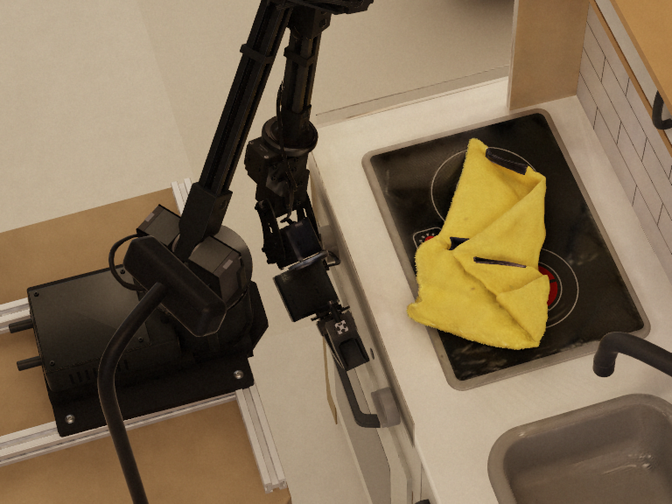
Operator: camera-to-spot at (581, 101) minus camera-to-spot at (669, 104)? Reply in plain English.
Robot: by 54 cm
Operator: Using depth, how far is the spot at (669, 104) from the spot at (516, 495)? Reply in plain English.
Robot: Just about 50 cm.
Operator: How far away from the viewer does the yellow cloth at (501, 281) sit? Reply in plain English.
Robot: I'd say 149 cm.
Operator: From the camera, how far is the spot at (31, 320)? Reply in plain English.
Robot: 145 cm or so.
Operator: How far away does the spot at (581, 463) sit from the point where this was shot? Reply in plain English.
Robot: 148 cm from the camera.
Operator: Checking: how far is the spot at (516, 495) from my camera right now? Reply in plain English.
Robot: The depth is 147 cm.
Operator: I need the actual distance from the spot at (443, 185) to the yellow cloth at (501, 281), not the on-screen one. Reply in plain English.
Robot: approx 14 cm
